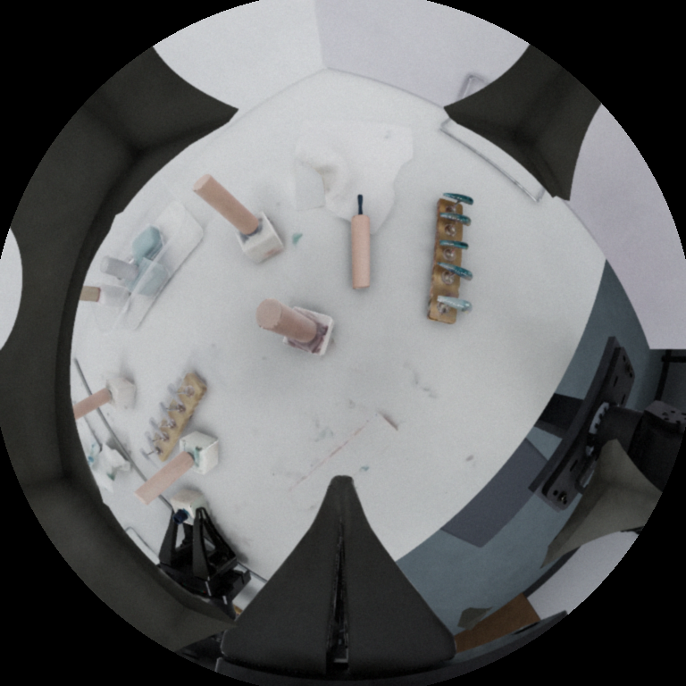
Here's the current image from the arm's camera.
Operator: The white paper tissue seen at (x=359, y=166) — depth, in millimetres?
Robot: 191
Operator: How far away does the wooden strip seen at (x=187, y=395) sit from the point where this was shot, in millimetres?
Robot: 183
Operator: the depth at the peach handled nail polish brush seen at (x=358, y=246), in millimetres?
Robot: 176
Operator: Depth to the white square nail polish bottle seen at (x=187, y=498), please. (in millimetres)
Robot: 176
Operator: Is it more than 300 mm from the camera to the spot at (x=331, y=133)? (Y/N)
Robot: N
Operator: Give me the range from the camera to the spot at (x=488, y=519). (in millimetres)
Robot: 459
